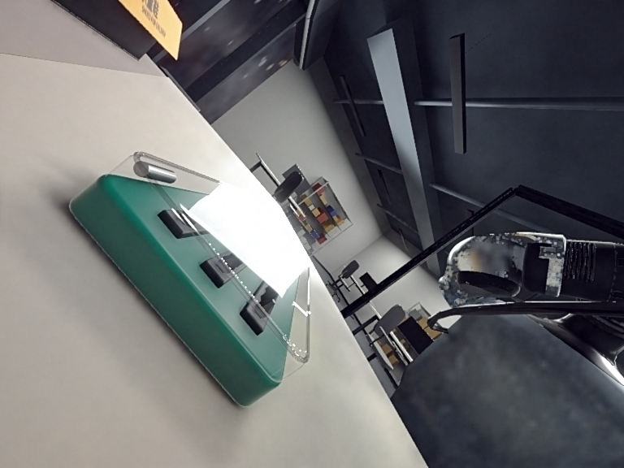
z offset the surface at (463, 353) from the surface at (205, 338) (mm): 264
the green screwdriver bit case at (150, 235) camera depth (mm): 66
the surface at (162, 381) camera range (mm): 58
